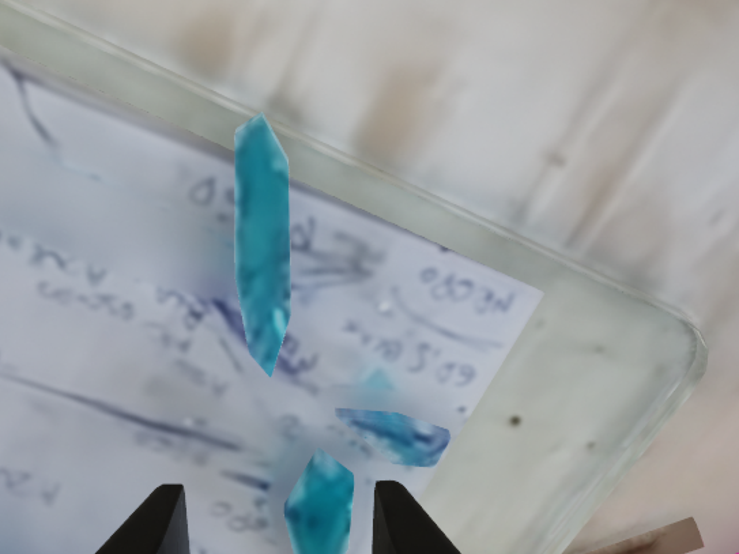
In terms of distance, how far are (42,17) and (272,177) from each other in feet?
0.146

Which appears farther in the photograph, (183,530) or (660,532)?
(660,532)

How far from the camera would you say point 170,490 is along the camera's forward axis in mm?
105

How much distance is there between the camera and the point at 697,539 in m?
0.204

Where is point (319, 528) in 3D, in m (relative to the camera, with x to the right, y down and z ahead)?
(-0.011, 0.053, 0.189)

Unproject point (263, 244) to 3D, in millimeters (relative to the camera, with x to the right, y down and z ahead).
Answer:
(-19, -6, 158)

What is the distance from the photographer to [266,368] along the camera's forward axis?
17.0 cm

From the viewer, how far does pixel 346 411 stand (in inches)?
7.00

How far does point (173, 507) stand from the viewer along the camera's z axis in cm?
10.0

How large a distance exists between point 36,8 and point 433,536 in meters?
0.105

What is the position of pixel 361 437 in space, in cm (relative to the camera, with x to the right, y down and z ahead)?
(-0.2, 3.2, 17.9)

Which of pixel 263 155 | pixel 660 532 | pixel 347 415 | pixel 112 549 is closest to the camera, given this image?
pixel 112 549

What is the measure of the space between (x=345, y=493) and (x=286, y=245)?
57 mm

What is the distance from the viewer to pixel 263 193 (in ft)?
0.504

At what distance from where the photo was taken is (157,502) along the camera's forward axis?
101mm

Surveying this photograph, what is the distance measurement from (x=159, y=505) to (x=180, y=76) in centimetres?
7.8

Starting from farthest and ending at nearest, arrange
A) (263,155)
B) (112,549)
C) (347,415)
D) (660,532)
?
(660,532), (347,415), (263,155), (112,549)

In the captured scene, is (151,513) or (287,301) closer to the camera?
(151,513)

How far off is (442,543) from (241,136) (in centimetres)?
8.2

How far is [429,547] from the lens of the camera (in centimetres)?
8.9

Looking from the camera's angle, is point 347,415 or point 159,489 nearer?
point 159,489

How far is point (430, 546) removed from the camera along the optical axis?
0.090 meters
